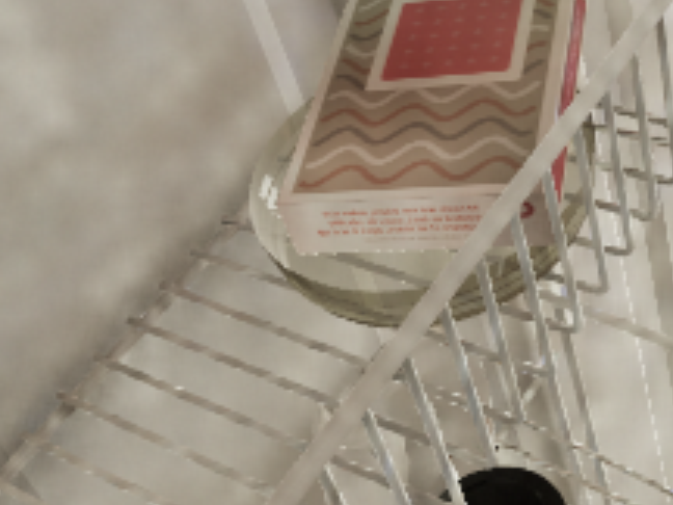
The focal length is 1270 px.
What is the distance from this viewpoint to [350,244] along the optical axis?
0.308 meters

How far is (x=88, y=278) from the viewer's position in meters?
0.337

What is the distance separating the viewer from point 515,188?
0.817ft

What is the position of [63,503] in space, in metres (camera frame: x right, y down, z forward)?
(-0.073, 0.067, 0.353)

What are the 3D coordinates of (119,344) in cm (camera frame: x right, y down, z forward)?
(-5.7, 2.4, 34.3)

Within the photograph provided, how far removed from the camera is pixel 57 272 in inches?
12.93

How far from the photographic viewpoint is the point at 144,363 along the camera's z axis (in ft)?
1.190

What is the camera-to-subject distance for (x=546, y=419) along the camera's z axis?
57.3 centimetres

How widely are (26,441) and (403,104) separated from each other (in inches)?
4.97

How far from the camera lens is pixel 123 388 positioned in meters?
0.359

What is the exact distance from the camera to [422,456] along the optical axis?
1.343 ft

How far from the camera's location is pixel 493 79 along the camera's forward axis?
31.2 cm

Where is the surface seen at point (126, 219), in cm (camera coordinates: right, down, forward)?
(-5.5, -0.9, 34.2)
